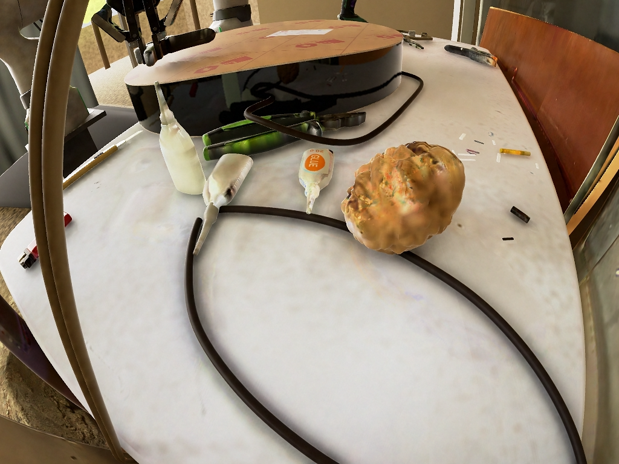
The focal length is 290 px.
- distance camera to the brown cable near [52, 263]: 43 mm
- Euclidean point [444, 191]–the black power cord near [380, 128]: 169 mm
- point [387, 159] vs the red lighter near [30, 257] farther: The red lighter near [30, 257]
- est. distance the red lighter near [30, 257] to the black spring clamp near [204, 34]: 358 mm
